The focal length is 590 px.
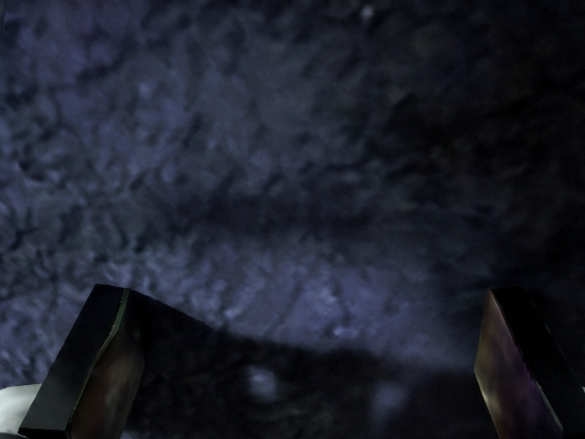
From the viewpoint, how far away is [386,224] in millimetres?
102

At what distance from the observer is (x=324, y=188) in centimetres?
9.9

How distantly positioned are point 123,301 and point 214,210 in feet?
0.080

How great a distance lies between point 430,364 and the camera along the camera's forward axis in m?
0.119

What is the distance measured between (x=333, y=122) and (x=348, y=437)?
0.075 m

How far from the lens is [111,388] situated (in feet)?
0.329

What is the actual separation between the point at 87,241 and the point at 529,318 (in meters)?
0.079

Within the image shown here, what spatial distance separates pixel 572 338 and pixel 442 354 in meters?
0.025

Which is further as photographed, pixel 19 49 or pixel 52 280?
pixel 52 280

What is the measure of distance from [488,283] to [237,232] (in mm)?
47

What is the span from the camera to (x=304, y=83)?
0.294 feet

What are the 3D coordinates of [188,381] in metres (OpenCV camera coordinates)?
(-0.022, 0.034, 0.124)

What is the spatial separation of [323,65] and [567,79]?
0.038m

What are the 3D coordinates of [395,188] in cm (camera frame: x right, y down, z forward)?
(1.7, -0.5, 9.9)

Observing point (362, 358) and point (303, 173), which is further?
point (362, 358)

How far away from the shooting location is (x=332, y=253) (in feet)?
0.346

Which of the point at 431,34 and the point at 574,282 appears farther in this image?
the point at 574,282

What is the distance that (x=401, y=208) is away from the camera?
0.100 metres

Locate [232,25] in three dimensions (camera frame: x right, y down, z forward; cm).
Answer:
(-0.9, -2.8, 8.5)

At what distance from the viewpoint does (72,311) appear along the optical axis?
0.114 metres

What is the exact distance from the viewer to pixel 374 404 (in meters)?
0.126
